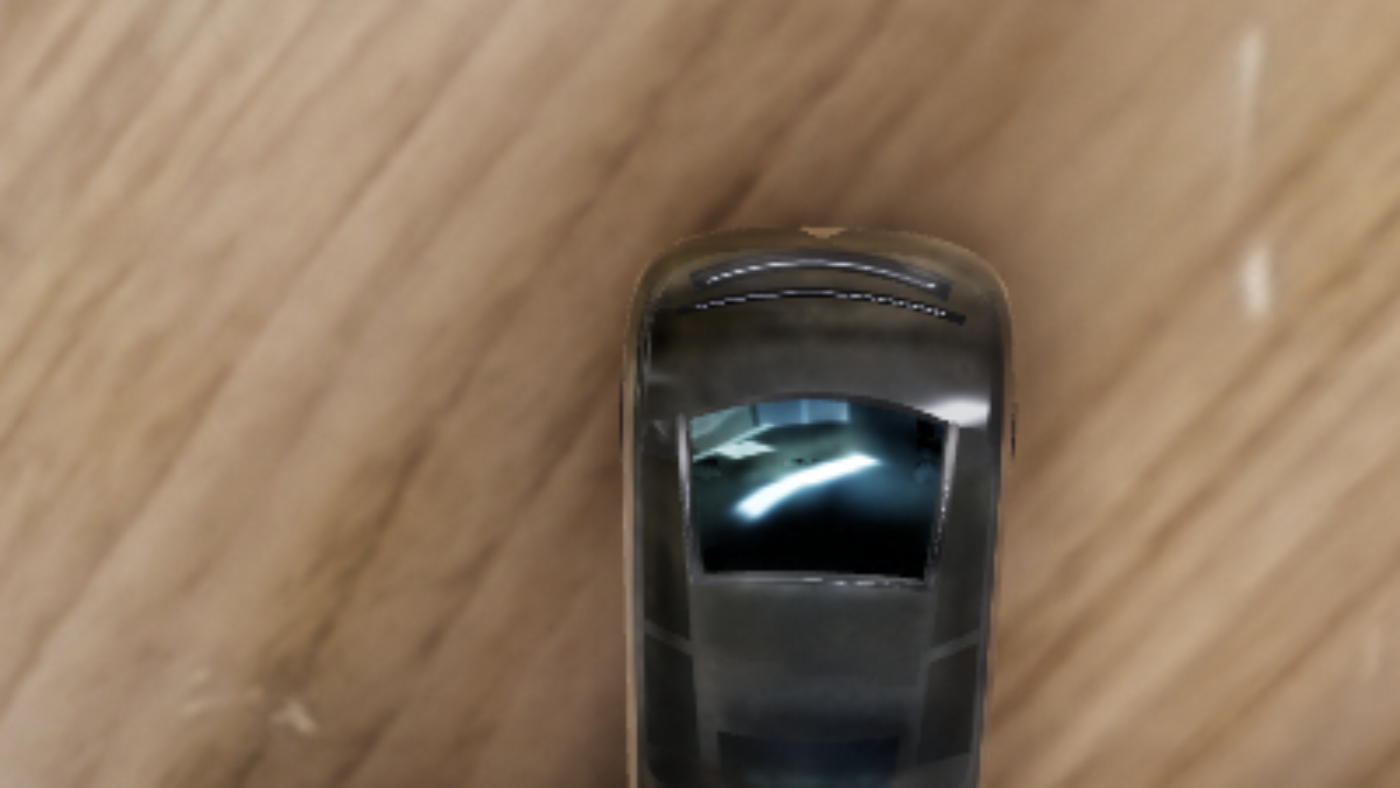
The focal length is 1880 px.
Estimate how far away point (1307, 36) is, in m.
0.146
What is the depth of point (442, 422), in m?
0.160
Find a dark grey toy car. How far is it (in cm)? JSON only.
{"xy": [880, 355], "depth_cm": 14.3}
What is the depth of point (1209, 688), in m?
0.169
